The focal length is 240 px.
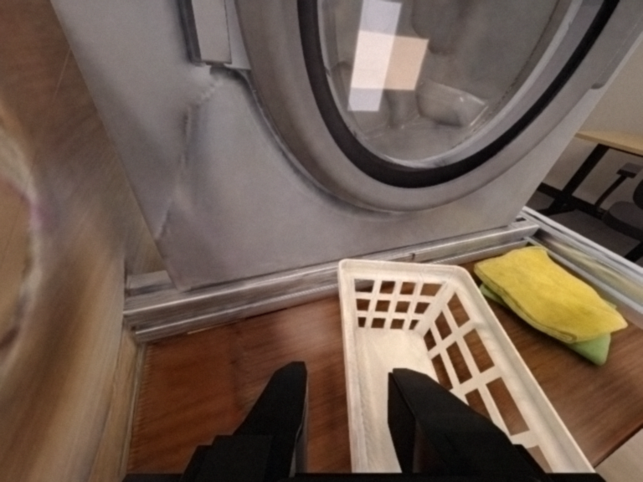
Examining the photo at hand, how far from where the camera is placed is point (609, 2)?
154mm

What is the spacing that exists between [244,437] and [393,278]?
15.7 cm

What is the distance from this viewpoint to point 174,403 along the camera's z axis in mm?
158

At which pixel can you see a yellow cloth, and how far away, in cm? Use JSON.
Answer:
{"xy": [547, 284], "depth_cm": 25.2}

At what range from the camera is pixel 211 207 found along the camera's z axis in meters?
0.148

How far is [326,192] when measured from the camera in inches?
7.01

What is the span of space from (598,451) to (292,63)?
29.1cm

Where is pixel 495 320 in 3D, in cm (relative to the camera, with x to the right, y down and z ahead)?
(11.0, 5.1, 15.5)

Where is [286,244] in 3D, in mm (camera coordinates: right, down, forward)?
(-27, 3, 189)

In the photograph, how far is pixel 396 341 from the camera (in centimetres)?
20.5

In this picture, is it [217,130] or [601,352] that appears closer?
[217,130]

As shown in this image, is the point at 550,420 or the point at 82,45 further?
the point at 550,420

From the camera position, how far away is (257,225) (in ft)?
0.552

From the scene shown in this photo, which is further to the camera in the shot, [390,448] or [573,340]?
[573,340]

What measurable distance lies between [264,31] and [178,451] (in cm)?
21.4

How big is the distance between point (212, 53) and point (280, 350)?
0.617 ft

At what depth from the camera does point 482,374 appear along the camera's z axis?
15.0 cm

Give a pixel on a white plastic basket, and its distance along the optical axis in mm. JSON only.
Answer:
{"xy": [376, 345], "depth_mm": 201}

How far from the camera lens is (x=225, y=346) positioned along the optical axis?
0.624 ft
